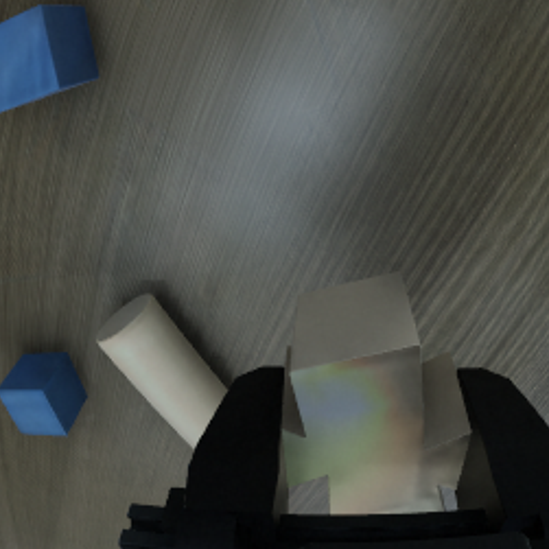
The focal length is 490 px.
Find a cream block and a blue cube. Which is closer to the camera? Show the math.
Cream block: pixel (366, 440), depth ≈ 10.0 cm
Blue cube: pixel (38, 399), depth ≈ 19.4 cm
Comparison: 10.0 < 19.4
Closer: cream block
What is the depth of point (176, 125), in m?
0.161
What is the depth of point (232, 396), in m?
0.104
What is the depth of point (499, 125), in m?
0.161
